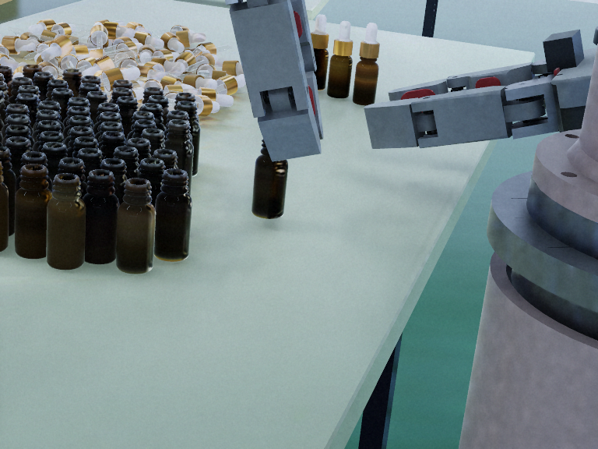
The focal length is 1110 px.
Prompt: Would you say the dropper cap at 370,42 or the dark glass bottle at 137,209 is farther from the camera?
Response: The dropper cap.

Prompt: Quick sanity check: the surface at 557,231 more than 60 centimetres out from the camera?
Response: No.

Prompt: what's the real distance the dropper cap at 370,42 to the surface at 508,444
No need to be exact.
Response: 71 centimetres.

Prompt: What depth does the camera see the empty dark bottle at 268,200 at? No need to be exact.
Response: 78 centimetres.

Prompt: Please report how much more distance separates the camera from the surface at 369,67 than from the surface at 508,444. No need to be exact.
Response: 66 centimetres.

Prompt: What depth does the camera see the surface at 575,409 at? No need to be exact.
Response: 43 centimetres.

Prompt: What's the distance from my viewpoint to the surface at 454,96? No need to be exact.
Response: 84 centimetres.

